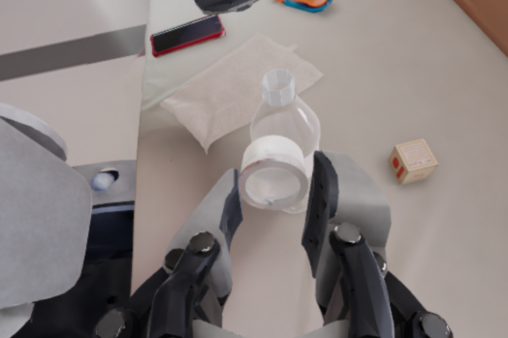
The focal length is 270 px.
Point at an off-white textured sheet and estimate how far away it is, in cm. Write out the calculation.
Position in the image: (214, 102)
Edges: (187, 127), (293, 52)
Apparent span = √((293 − 187)² + (127 − 52)²) = 130 px
Actual span ≈ 26.2 cm
Depth = focal length × actual span ÷ apparent span = 270 × 26.2 ÷ 130 = 54.4 cm
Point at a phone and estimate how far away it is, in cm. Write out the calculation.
Position in the image: (167, 44)
Edges: (151, 46), (222, 24)
Apparent span = √((222 − 151)² + (46 − 24)²) = 74 px
Actual span ≈ 16.7 cm
Depth = focal length × actual span ÷ apparent span = 270 × 16.7 ÷ 74 = 60.9 cm
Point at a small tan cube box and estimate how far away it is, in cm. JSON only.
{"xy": [414, 169], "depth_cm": 36.3}
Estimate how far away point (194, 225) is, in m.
0.10
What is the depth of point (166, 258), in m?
0.09
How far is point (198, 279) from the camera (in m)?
0.08
